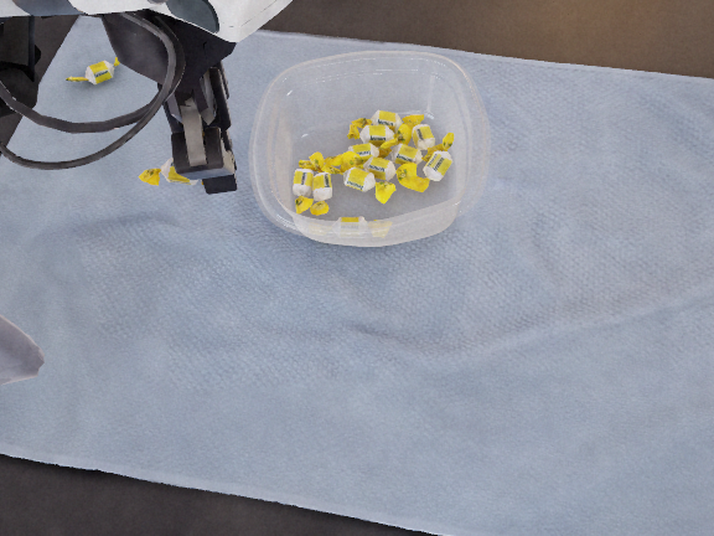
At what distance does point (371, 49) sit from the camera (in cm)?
78.6

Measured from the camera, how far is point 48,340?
0.642 m

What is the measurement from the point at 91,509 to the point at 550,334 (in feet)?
1.084

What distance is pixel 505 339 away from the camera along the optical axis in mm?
627

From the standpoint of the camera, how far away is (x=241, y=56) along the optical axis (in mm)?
788

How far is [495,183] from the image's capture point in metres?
0.705

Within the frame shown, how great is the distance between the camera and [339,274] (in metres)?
0.665

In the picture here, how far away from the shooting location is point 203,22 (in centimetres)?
40.1

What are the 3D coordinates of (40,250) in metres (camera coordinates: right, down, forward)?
(-0.243, -0.014, 0.686)

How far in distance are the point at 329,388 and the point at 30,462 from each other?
208 millimetres

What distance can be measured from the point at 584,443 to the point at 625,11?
1.347ft

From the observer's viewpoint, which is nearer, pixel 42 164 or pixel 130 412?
pixel 42 164

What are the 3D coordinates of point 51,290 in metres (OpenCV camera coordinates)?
(-0.227, 0.017, 0.664)

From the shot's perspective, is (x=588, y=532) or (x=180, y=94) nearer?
(x=180, y=94)

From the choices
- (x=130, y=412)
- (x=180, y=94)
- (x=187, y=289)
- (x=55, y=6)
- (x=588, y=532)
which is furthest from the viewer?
(x=187, y=289)

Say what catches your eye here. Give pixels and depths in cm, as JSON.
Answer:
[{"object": "sweet", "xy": [101, 73], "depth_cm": 77.2}]

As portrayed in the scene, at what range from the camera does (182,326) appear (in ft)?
2.135

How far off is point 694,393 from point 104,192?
45.9 cm
